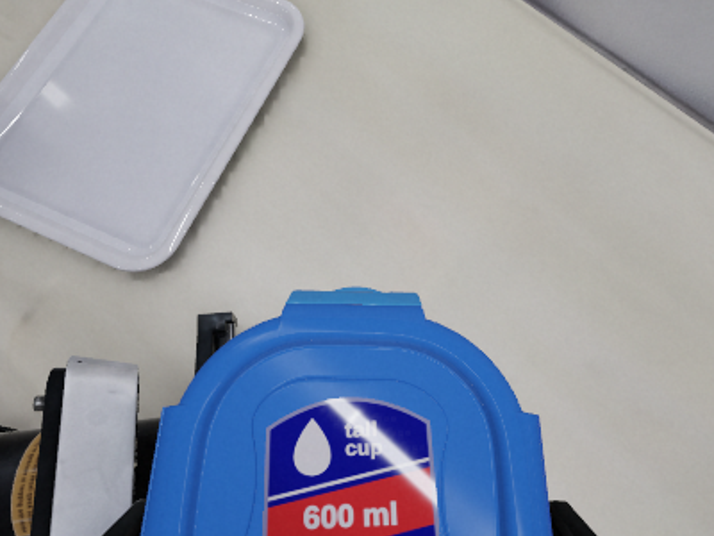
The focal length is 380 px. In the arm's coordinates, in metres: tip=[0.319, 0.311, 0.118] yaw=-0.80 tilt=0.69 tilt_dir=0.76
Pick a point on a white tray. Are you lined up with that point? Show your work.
White tray: at (166, 86)
Going straight down, the gripper lands at: (358, 452)
Offset right in the picture ≈ -0.153 m
Offset up in the picture ≈ 0.279 m
Picture right, in the arm's axes = (cos(yaw), sin(yaw)) = (cos(-0.80), sin(-0.80)) = (0.697, -0.717)
Picture up, in the arm's axes = (-sin(yaw), cos(yaw)) = (0.717, 0.697)
Move = offset right × picture right + offset up × picture up = -0.153 × (0.697, -0.717) + 0.279 × (0.717, 0.697) = (0.093, 0.304) m
New position = tip + move = (0.319, 0.311) + (0.093, 0.304) = (0.412, 0.615) m
Distance to move = √(0.093² + 0.304²) = 0.318 m
Lined up (within 0.02 m)? 0.318 ≥ 0.02, so no
